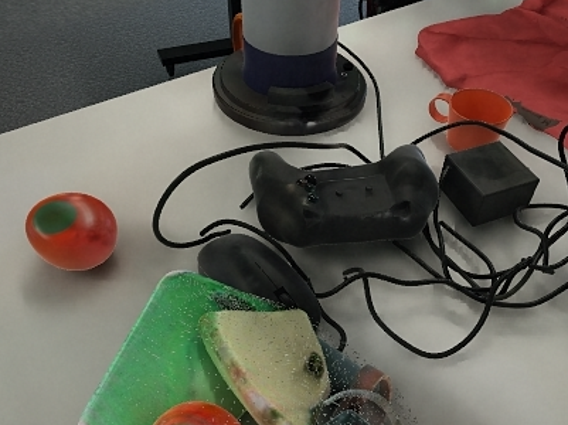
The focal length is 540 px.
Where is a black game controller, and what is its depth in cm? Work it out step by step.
Location: (329, 208)
Opposite edges: (255, 200), (438, 192)
Apparent span = √((438 - 255)² + (200 - 192)²) = 183 px
Actual span ≈ 13.9 cm
Distance = focal length × actual span / apparent span = 540 × 13.9 / 183 = 41.0 cm
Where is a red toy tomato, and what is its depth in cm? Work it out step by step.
Location: (78, 218)
Opposite edges: (71, 192), (71, 270)
Apparent span = 270 - 192 = 78 px
Actual span ≈ 5.7 cm
Distance = focal length × actual span / apparent span = 540 × 5.7 / 78 = 39.5 cm
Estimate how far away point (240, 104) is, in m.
0.52
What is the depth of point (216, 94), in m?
0.54
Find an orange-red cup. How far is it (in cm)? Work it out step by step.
Location: (458, 102)
Opposite edges: (429, 102), (512, 111)
Apparent span = √((512 - 429)² + (111 - 102)²) = 83 px
Actual span ≈ 7.7 cm
Distance = focal length × actual span / apparent span = 540 × 7.7 / 83 = 50.1 cm
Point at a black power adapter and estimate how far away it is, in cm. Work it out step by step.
Location: (483, 200)
Opposite edges: (454, 206), (515, 156)
Apparent span = √((515 - 454)² + (206 - 156)²) = 79 px
Actual span ≈ 6.5 cm
Distance = focal length × actual span / apparent span = 540 × 6.5 / 79 = 44.4 cm
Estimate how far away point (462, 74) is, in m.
0.59
